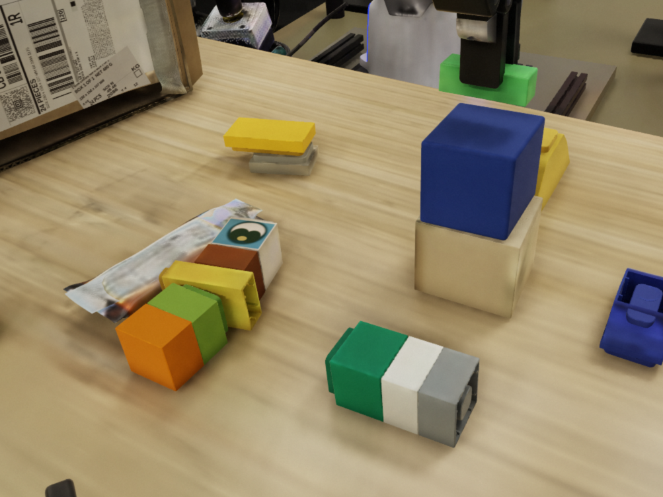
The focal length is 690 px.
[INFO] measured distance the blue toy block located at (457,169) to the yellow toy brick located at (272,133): 22 cm
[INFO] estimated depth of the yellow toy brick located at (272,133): 53 cm
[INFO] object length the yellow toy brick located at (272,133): 7 cm
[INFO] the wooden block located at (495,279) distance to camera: 39 cm
